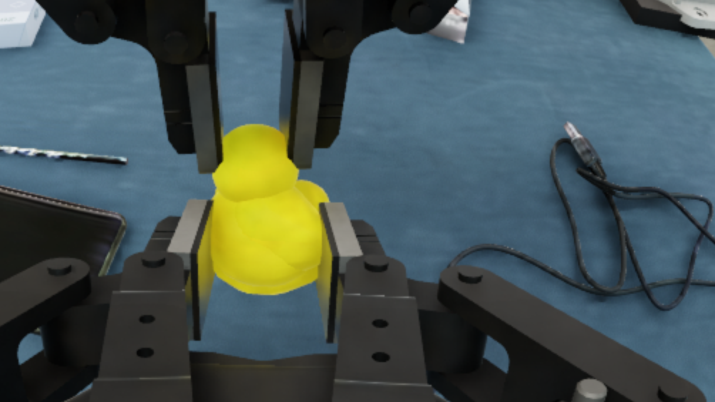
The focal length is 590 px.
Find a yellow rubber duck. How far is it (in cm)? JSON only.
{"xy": [279, 211], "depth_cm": 14.4}
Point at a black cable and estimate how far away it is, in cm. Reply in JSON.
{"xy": [594, 161], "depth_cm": 31.7}
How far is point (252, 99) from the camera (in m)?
0.366
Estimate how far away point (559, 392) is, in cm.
8.1
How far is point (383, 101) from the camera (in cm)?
36.9
